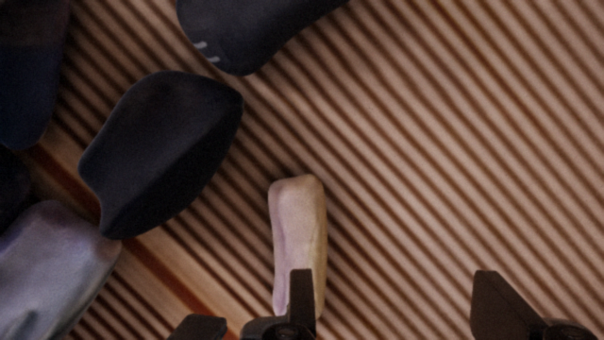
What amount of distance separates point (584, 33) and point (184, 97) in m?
0.189

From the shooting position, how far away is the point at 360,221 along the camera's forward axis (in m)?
0.258

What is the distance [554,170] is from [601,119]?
3.3cm

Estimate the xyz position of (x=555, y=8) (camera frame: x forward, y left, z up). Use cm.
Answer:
(23.7, -12.0, 7.6)

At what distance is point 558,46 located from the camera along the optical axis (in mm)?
240

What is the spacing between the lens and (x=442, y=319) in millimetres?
268

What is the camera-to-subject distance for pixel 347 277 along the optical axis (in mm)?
264

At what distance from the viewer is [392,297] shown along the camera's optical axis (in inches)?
10.46

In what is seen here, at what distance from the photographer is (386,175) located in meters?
0.253

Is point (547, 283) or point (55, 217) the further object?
point (547, 283)

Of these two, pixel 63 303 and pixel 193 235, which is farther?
pixel 193 235

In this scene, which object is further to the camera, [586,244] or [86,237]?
[586,244]

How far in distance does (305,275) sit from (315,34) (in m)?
0.131

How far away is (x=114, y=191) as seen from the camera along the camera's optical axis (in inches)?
8.42

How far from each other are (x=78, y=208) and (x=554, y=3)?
0.832 feet

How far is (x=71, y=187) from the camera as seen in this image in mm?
254

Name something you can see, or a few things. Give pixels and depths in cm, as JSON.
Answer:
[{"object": "black rolled socks", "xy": [128, 169], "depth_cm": 21.1}]

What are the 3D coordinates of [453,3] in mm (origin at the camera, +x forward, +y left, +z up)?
(236, -71, 79)
